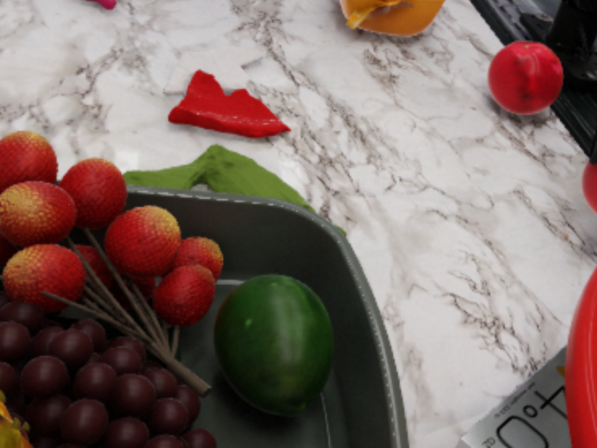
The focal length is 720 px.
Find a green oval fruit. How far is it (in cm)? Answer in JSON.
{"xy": [251, 335], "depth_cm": 37.3}
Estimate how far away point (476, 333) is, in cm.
50.3
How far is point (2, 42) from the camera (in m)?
0.657
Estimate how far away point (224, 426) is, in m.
0.389
